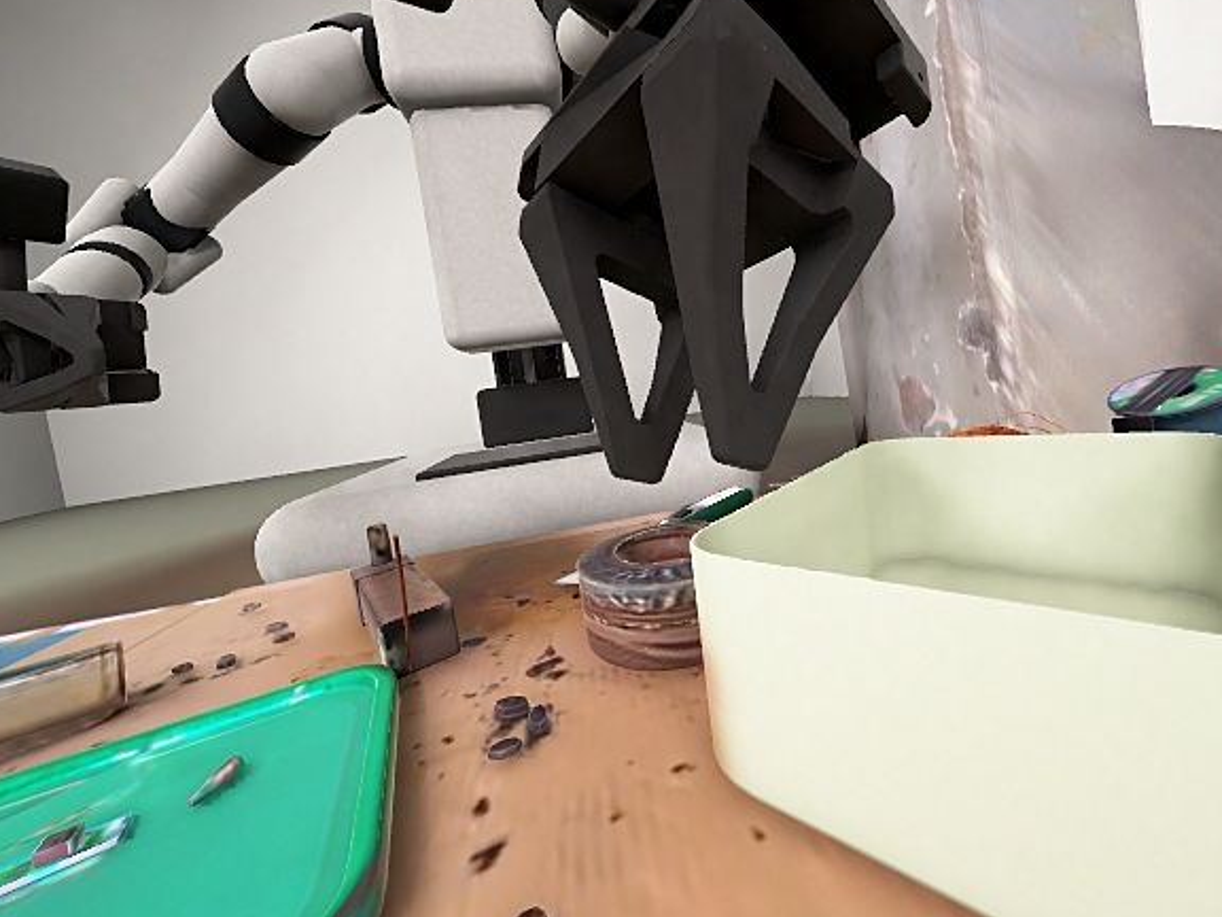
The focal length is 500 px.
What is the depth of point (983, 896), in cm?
10.0
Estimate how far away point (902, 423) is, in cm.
52.2
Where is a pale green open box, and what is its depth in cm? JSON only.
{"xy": [1097, 595], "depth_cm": 21.1}
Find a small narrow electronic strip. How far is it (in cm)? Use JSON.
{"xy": [88, 841], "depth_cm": 14.6}
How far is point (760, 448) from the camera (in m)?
0.102
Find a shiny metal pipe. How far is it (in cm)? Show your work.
Position in the image: (9, 705)
Endpoints: (40, 660), (61, 723)
Size in the image = √((61 − 40)² + (723 − 660)²) = 66 px
Physical size ≈ 2.9 cm
Distance = focal length × physical size / size in the image = 500 × 2.9 / 66 = 22.0 cm
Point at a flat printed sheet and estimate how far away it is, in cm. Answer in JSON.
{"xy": [20, 646], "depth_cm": 34.3}
